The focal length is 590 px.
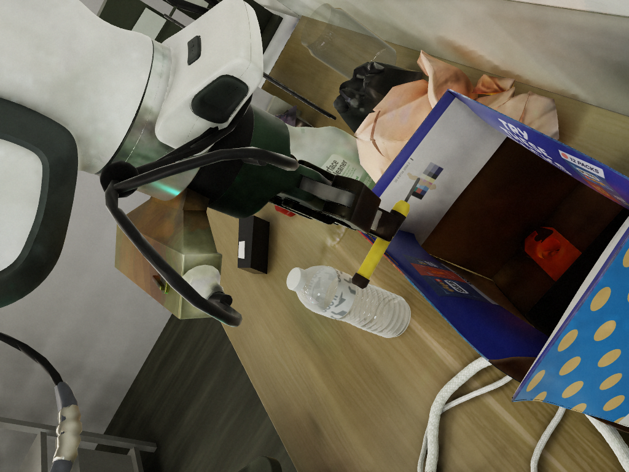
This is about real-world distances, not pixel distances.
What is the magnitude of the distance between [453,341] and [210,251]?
1.627 feet

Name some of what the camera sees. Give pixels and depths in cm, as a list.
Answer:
- thick white rope (446, 393): 70.5 cm
- thin white rope (538, 447): 60.0 cm
- small black box (249, 241): 117.4 cm
- clear container (333, 27): 98.6 cm
- plastic water bottle (355, 308): 75.6 cm

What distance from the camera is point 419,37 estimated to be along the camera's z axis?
91.3 cm

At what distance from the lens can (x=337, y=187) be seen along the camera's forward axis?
390 mm

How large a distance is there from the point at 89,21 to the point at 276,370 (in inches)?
31.13

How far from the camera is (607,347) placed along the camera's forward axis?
1.416ft

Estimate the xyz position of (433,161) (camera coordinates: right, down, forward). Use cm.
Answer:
(11.8, -7.3, 58.5)

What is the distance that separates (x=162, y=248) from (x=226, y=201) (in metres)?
0.06

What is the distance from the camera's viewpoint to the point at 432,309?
0.79 m

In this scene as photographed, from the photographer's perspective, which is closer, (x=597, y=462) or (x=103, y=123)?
(x=103, y=123)

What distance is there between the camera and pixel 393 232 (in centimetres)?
47.6

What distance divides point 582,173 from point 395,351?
1.394 feet

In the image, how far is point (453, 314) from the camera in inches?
18.47

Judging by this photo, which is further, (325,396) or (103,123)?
(325,396)

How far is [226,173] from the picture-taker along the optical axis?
0.36 meters

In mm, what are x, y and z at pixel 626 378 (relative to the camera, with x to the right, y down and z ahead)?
(250, 114, 476)

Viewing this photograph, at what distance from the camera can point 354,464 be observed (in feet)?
2.63

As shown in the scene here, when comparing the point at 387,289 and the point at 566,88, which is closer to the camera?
the point at 566,88
